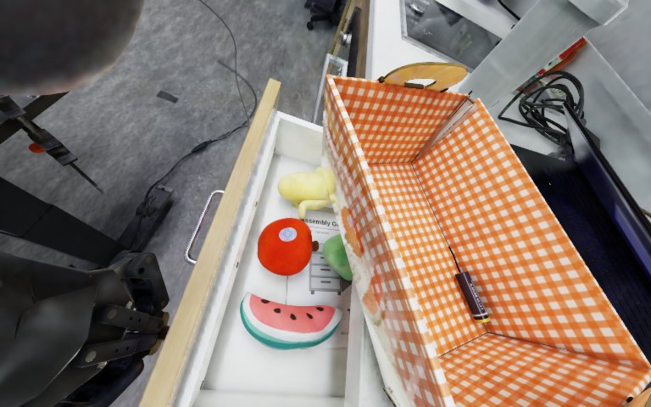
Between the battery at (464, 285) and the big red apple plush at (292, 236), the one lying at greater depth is the big red apple plush.
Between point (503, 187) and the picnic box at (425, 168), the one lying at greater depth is the picnic box at (425, 168).
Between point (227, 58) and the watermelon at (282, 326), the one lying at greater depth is point (227, 58).
